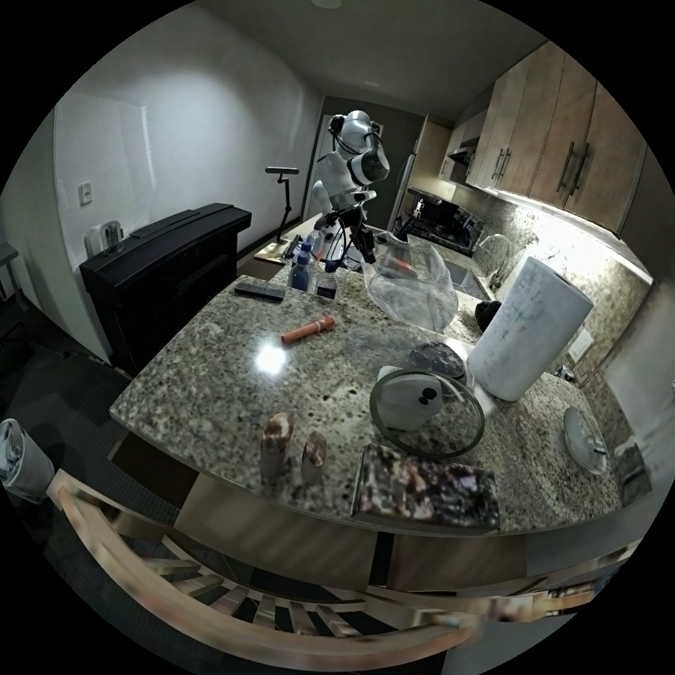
> Would the wooden chair at (249,528) be more than 98 centimetres from the camera in this shot? Return JSON.
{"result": false}
> How far does the mottled rectangular block at (444,486) lie from the point of view of this shot in cm? A rough figure will do. Return JSON.
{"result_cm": 26}
> In three-dimensional space, how far apart are the mottled rectangular block at (444,486) and the wall cupboard door at (583,203) in cm? A rough figure will do. Return JSON.
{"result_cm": 82}
> Give me the depth of the small cylinder at (314,468). Answer in cm. A rough figure will do. Return JSON.
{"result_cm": 26}
> How far from the camera would you say point (189,507) is in cm? A rough figure will do. Return JSON.
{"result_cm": 43}
> Need the farther of the glass pot lid at (449,410) and point (509,254) from the camera. Return JSON.
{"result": "point (509,254)"}
